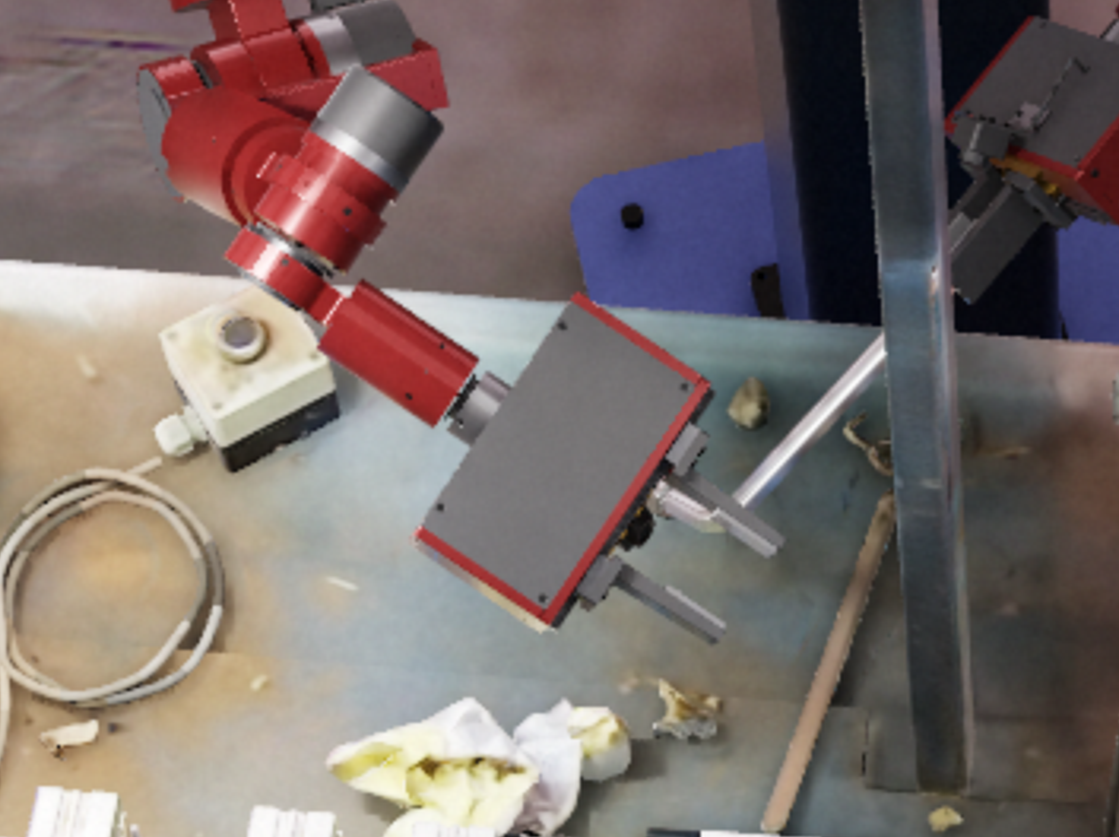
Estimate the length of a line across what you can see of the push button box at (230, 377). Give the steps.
Actual span ≈ 9.0 cm
Edge pixels: (199, 314), (269, 453)
Span in pixels = √((269 − 199)² + (453 − 314)²) = 156 px
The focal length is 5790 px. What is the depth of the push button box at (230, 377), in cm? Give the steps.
Distance from the camera = focal length × actual span ÷ span in pixels = 5790 × 9.0 ÷ 156 = 334.0 cm
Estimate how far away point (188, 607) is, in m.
3.335
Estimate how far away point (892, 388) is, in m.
2.833
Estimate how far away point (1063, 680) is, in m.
3.248
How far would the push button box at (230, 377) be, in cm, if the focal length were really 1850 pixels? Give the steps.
Distance from the camera = focal length × actual span ÷ span in pixels = 1850 × 9.0 ÷ 156 = 106.7 cm
